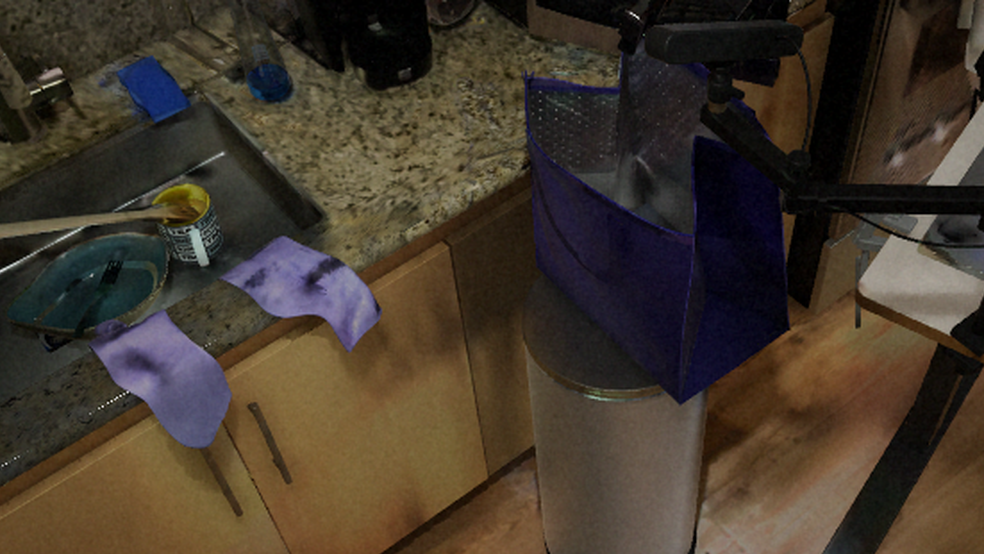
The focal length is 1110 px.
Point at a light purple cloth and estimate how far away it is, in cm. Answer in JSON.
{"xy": [318, 292], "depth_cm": 144.2}
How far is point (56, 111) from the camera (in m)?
1.672
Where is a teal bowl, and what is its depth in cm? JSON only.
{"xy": [54, 283], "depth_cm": 160.3}
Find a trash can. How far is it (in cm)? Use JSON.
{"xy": [593, 419], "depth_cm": 163.5}
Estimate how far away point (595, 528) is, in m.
1.892
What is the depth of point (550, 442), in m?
1.764
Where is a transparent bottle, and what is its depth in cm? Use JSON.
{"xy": [254, 43], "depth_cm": 158.5}
